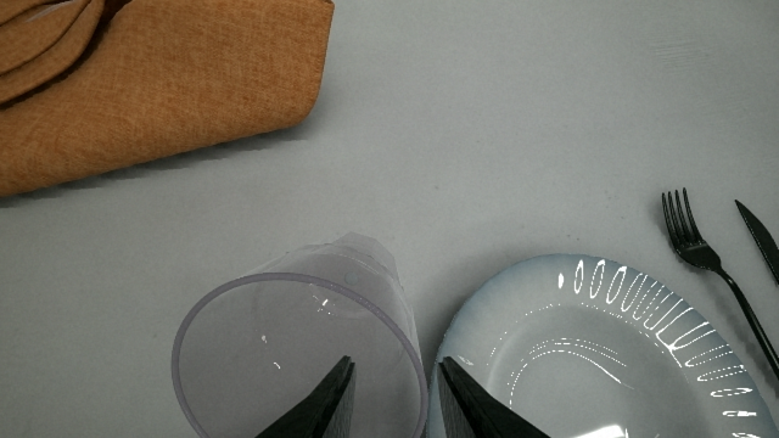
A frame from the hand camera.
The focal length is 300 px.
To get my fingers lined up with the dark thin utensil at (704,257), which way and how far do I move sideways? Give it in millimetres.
right: 231
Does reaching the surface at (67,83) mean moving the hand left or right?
left
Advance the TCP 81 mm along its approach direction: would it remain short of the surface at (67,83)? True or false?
True
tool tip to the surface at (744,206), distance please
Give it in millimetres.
324
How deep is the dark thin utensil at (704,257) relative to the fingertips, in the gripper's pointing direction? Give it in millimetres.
99
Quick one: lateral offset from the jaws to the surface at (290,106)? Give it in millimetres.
left: 70
